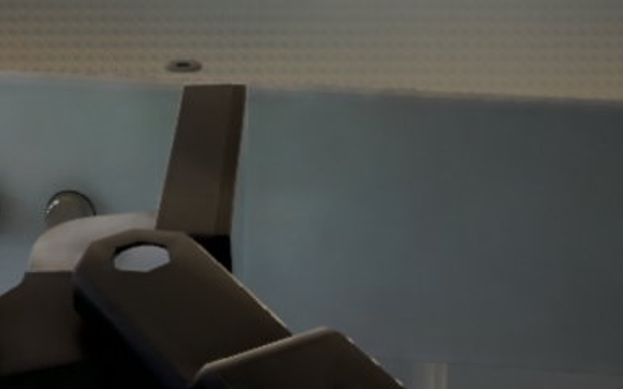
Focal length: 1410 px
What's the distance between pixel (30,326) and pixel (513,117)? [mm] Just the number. 125
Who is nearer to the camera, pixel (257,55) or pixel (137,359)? pixel (137,359)
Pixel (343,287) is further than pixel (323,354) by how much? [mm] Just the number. 143
